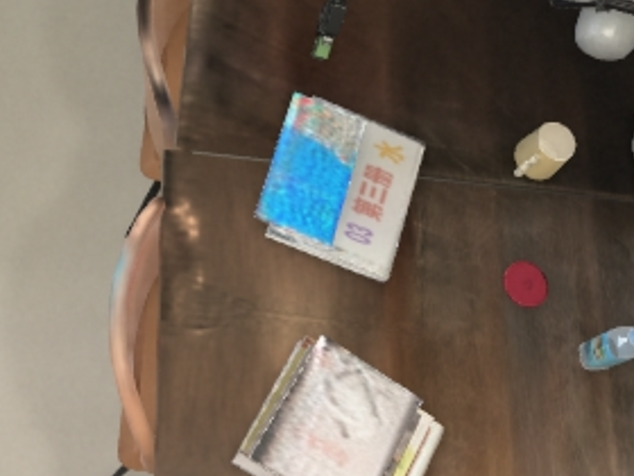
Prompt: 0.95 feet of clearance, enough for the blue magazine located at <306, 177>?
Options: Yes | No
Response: Yes

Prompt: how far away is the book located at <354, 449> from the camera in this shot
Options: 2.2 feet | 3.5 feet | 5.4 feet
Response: 5.4 feet

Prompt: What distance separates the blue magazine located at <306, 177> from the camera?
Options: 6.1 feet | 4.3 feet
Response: 6.1 feet

